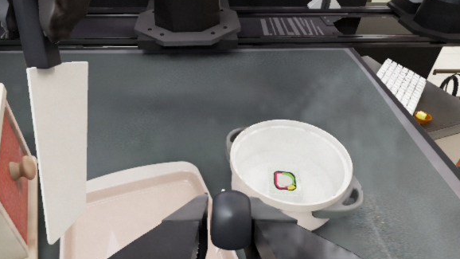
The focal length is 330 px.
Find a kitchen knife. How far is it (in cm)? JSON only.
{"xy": [222, 217], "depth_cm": 9.7}
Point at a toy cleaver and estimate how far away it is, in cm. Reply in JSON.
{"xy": [60, 187], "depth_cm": 17.8}
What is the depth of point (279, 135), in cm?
37.8
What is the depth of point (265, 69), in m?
0.582
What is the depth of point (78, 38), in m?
0.634
